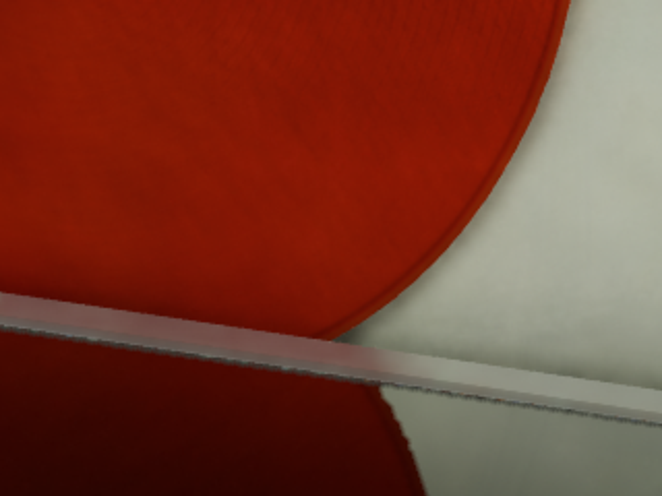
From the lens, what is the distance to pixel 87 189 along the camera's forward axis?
0.378 m

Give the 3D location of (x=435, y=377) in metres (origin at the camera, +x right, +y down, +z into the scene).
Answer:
(0.035, 0.043, 0.340)

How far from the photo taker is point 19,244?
379 millimetres

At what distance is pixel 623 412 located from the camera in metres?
0.341

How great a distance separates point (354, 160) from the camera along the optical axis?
0.385 meters

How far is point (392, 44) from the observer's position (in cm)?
38.1

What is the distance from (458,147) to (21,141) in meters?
0.167

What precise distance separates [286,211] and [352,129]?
0.133 feet

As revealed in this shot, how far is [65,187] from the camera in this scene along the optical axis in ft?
1.238

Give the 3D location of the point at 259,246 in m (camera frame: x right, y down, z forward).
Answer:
(-0.028, -0.001, 0.387)

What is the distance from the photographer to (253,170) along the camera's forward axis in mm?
383

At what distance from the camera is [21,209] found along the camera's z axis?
377mm

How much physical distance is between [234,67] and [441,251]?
0.107m

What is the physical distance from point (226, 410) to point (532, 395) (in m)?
0.118

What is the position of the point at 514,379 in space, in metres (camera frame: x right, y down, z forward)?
(0.063, 0.046, 0.357)

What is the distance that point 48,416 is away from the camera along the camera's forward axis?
0.786 feet
